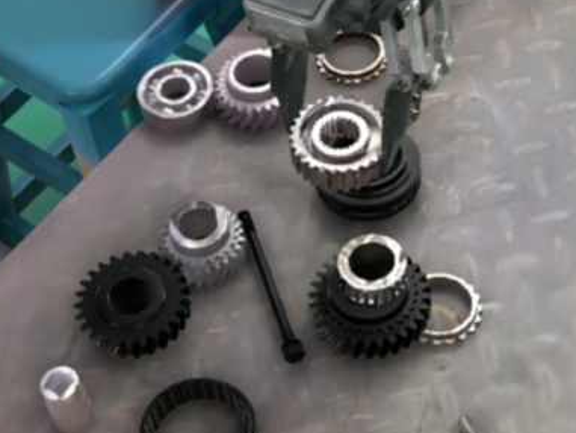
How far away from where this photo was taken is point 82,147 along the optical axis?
138.6 cm

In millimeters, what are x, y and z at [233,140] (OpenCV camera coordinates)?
(-36, -51, 922)

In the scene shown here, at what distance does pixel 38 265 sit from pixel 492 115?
0.309 m

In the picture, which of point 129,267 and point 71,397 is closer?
point 71,397

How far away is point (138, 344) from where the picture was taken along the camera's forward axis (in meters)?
0.802

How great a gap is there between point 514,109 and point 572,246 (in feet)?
0.369

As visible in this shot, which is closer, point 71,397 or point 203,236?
point 71,397

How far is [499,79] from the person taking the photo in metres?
0.931

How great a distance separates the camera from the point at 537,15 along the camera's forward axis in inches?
37.86

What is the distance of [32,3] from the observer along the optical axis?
4.658ft

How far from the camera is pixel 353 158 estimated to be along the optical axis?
763 millimetres

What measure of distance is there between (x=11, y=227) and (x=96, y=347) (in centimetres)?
88.2

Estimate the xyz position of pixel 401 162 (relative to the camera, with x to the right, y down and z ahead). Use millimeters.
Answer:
(70, -33, 860)

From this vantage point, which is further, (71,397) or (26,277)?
(26,277)

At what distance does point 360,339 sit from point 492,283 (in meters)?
0.094

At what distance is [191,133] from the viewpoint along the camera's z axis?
0.928 metres

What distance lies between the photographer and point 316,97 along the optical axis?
937 millimetres
